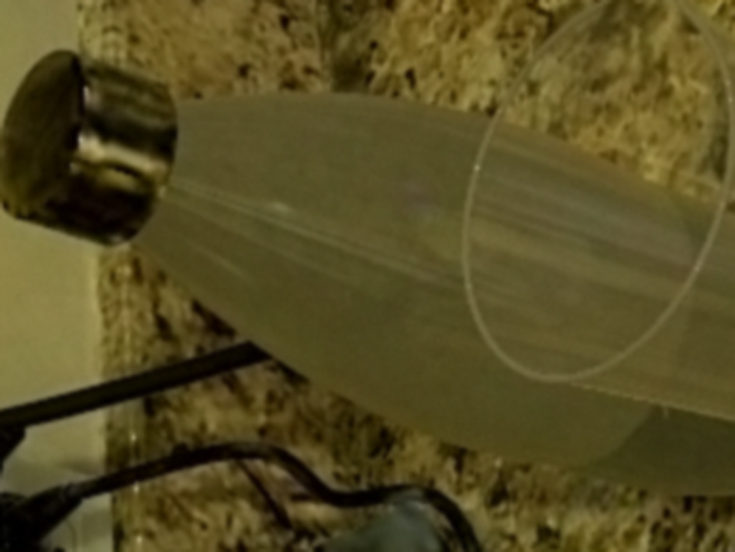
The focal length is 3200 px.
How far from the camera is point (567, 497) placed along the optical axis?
104.1 cm

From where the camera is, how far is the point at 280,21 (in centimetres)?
121.3

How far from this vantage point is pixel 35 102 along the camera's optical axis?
80.7 cm

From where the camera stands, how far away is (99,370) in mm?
1097

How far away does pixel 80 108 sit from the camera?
79.0 centimetres

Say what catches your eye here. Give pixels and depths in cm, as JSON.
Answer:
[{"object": "plastic cup", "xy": [677, 207], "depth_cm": 86.0}]

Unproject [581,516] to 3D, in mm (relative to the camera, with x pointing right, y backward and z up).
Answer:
(69, -1033, -78)

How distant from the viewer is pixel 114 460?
107.5 centimetres

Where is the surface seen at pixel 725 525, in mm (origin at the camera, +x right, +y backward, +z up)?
(110, -978, -76)

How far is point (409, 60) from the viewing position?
3.860 feet

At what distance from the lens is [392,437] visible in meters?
1.12
